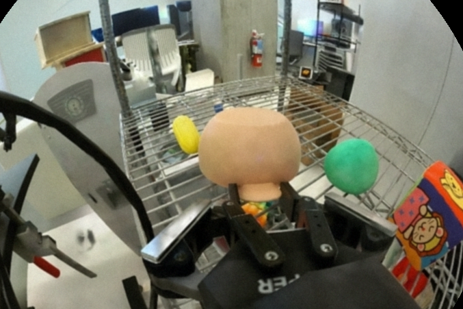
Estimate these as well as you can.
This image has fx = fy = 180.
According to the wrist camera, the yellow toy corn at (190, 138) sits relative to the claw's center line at 3.9 centimetres up.
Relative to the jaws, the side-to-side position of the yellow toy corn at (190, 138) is 7.4 centimetres left.
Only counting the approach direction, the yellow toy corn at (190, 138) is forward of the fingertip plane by 7.7 centimetres.
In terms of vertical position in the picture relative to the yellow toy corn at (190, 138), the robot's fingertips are further down.
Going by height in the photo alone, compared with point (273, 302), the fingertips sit higher.
